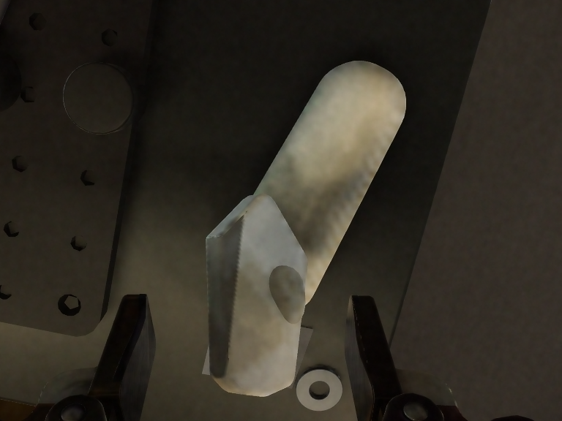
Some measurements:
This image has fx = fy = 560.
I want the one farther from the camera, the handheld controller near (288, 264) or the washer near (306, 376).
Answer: The washer is farther.
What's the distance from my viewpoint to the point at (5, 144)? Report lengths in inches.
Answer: Roughly 7.8 inches from the viewpoint.
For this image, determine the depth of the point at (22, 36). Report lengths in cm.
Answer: Roughly 19.1 centimeters from the viewpoint.
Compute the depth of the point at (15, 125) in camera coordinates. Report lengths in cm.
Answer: The point at (15, 125) sits about 19.7 centimeters away.
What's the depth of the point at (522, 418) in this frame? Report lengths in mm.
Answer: Maybe 116 millimeters.
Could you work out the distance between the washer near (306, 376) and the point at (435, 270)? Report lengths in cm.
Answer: approx 113.0 centimeters
